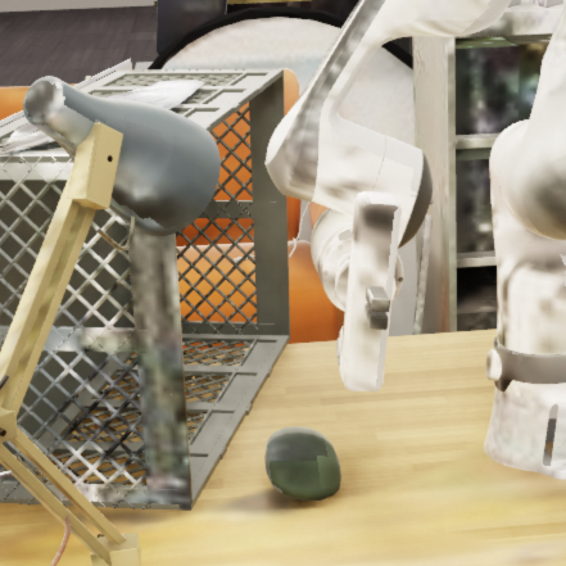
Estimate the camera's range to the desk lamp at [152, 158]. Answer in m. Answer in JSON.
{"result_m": 1.24}
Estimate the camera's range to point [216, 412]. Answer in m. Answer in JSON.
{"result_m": 1.79}
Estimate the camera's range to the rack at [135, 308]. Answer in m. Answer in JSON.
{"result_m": 1.46}
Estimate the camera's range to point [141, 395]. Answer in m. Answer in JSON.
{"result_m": 1.49}
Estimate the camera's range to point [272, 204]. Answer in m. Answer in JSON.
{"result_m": 2.01}
